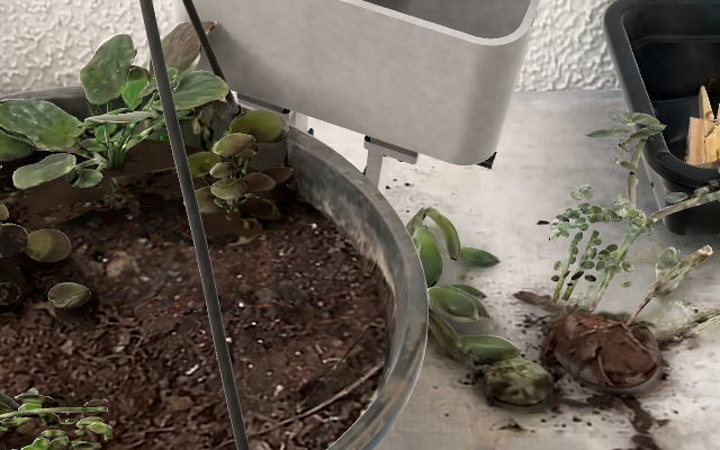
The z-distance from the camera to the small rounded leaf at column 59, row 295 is 55.4 centimeters.
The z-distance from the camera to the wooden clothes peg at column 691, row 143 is 78.2 centimeters.
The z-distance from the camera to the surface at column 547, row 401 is 65.6 centimeters.
